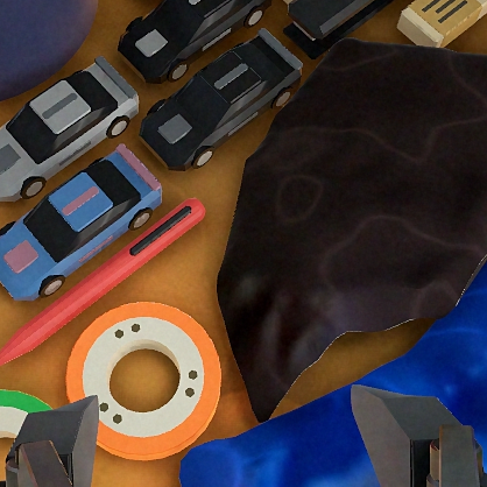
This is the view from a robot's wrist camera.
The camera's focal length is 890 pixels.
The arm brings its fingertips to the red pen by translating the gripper 0.043 meters to the left, 0.013 meters up and 0.087 meters forward.
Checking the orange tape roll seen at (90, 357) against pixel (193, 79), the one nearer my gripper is the orange tape roll seen at (90, 357).
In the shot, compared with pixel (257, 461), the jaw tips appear higher.
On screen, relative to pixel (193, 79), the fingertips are lower.
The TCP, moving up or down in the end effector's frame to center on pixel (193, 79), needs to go 0.088 meters up.
